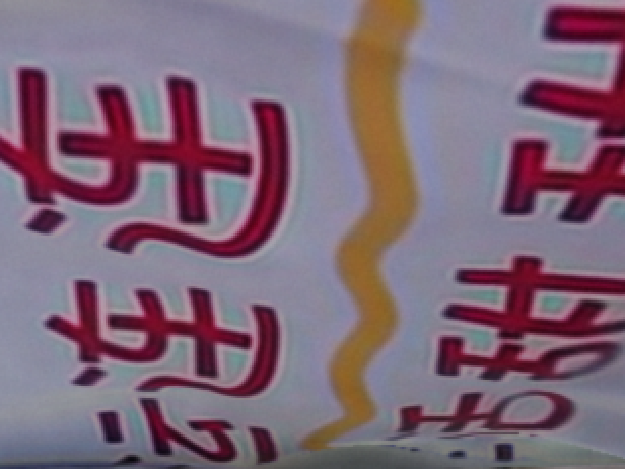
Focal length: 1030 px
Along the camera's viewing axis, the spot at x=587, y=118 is eight inches out.
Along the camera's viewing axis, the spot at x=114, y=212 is nine inches out.
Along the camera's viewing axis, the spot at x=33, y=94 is eight inches out.
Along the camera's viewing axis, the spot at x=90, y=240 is ten inches out.
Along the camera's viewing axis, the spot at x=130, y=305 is eleven inches out.
